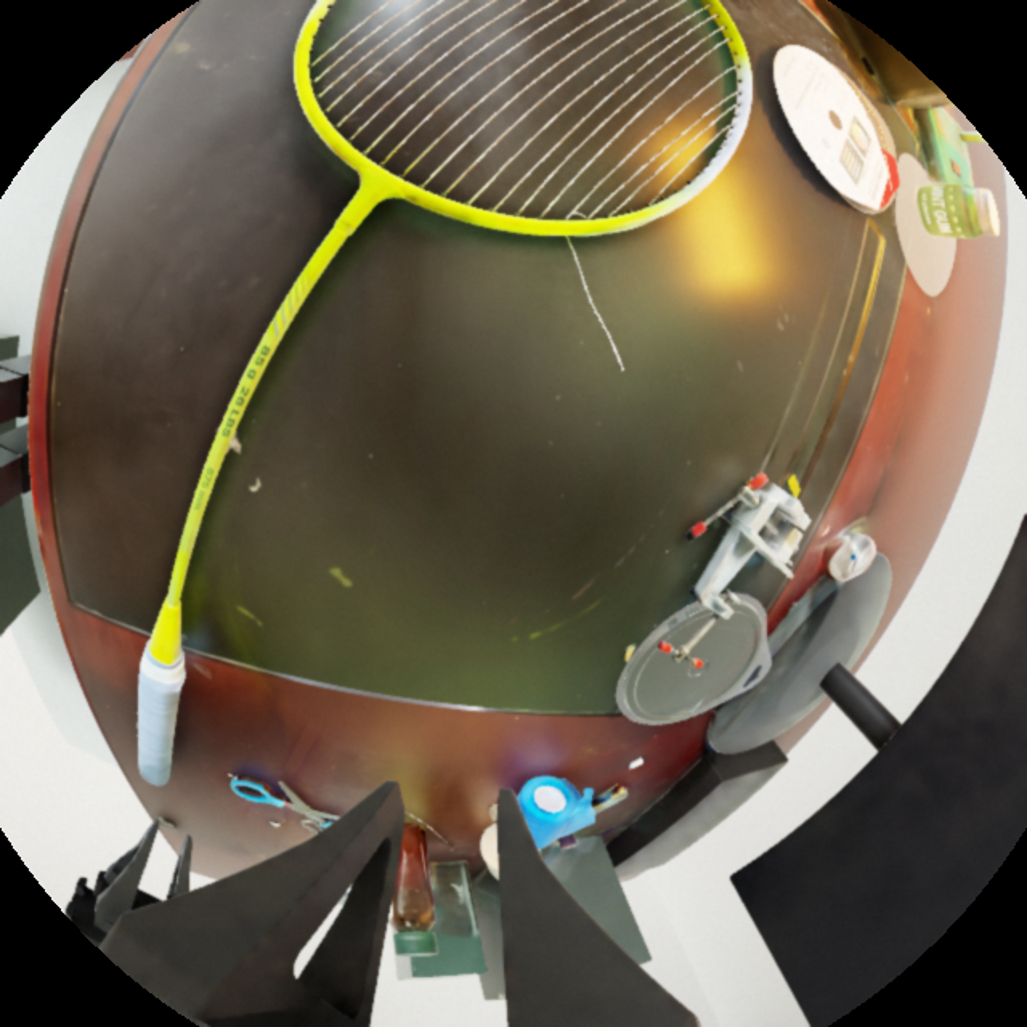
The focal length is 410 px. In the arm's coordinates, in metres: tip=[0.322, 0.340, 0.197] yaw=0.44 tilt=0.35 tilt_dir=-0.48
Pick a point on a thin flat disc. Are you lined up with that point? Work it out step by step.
Thin flat disc: at (838, 180)
Spot straight below the gripper: (425, 561)
Gap right in the image ≈ 0.242 m
Gap up in the image ≈ 0.228 m
Image right, in the arm's axes = (cos(yaw), sin(yaw)) = (cos(0.44), sin(0.44)) = (0.905, 0.426)
Image up, in the arm's axes = (-sin(yaw), cos(yaw)) = (-0.426, 0.905)
Move = gap right × image right + gap up × image up = 0.242 × (0.905, 0.426) + 0.228 × (-0.426, 0.905) = (0.122, 0.309) m
Target = tip + move = (0.322, 0.340) + (0.122, 0.309) = (0.444, 0.649) m
Distance to move = √(0.122² + 0.309²) = 0.332 m
Lined up (within 0.02 m)? 0.332 ≥ 0.02, so no
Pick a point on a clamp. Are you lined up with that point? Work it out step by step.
Clamp: at (782, 541)
Spot straight below the gripper: (425, 561)
Gap right in the image ≈ 0.203 m
Gap up in the image ≈ -0.003 m
Image right, in the arm's axes = (cos(yaw), sin(yaw)) = (cos(0.44), sin(0.44)) = (0.905, 0.426)
Image up, in the arm's axes = (-sin(yaw), cos(yaw)) = (-0.426, 0.905)
Move = gap right × image right + gap up × image up = 0.203 × (0.905, 0.426) + (-0.003) × (-0.426, 0.905) = (0.185, 0.084) m
Target = tip + move = (0.322, 0.340) + (0.185, 0.084) = (0.507, 0.424) m
Distance to move = √(0.185² + 0.084²) = 0.203 m
Lined up (within 0.02 m)? 0.203 ≥ 0.02, so no
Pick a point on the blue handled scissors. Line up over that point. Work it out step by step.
Blue handled scissors: at (254, 783)
Spot straight below the gripper: (425, 561)
Gap right in the image ≈ -0.170 m
Gap up in the image ≈ -0.191 m
Image right, in the arm's axes = (cos(yaw), sin(yaw)) = (cos(0.44), sin(0.44)) = (0.905, 0.426)
Image up, in the arm's axes = (-sin(yaw), cos(yaw)) = (-0.426, 0.905)
Move = gap right × image right + gap up × image up = -0.170 × (0.905, 0.426) + (-0.191) × (-0.426, 0.905) = (-0.072, -0.245) m
Target = tip + move = (0.322, 0.340) + (-0.072, -0.245) = (0.250, 0.095) m
Distance to move = √((-0.072)² + (-0.245)²) = 0.255 m
Lined up before moving (within 0.02 m)? 0.255 ≥ 0.02, so no
